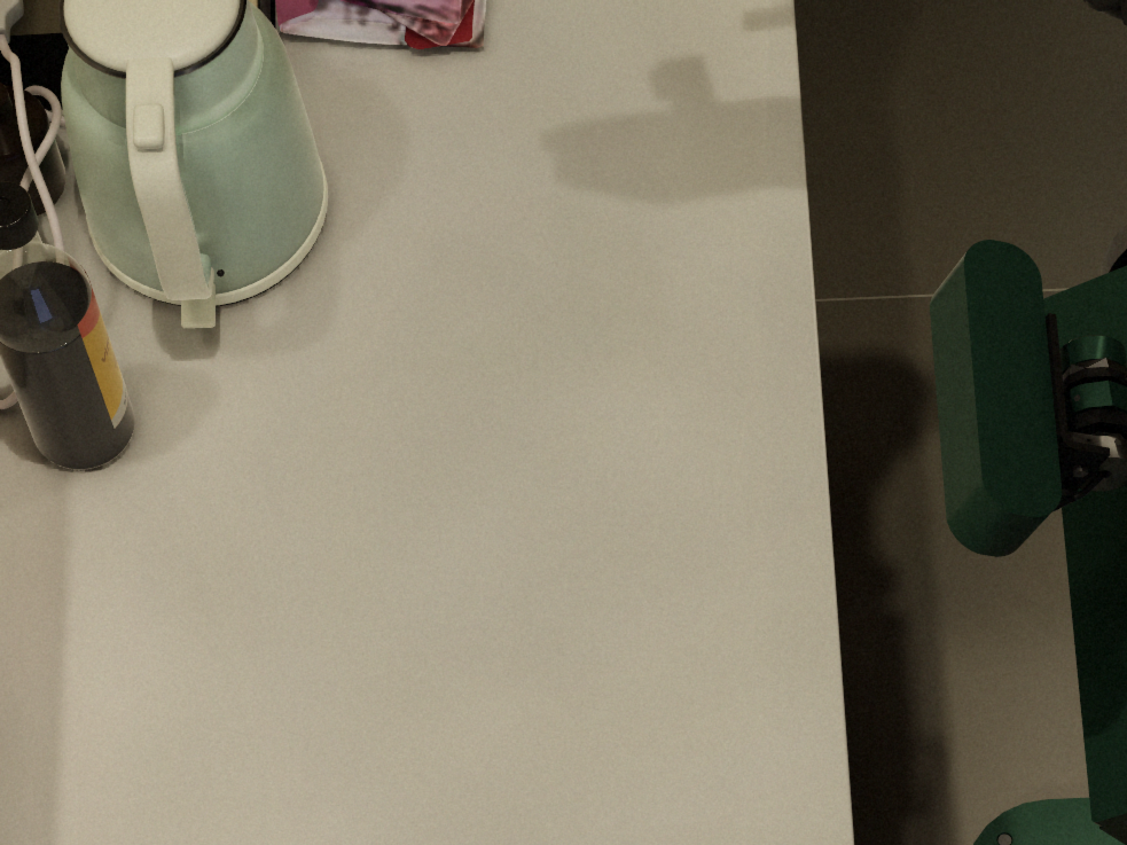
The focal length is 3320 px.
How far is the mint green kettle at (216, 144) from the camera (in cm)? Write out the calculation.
Physical size ≈ 15.0 cm
Opposite edges: (75, 178), (309, 122)
Size in the image = √((309 − 75)² + (178 − 122)²) = 241 px
Depth = focal length × physical size / size in the image = 3320 × 15.0 / 241 = 206.6 cm
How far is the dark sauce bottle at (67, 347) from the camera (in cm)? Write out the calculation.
Physical size ≈ 6.5 cm
Opposite edges: (5, 369), (108, 334)
Size in the image = √((108 − 5)² + (369 − 334)²) = 109 px
Depth = focal length × physical size / size in the image = 3320 × 6.5 / 109 = 198.0 cm
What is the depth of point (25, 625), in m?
2.06
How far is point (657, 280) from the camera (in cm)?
216.0
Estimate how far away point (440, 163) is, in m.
2.20
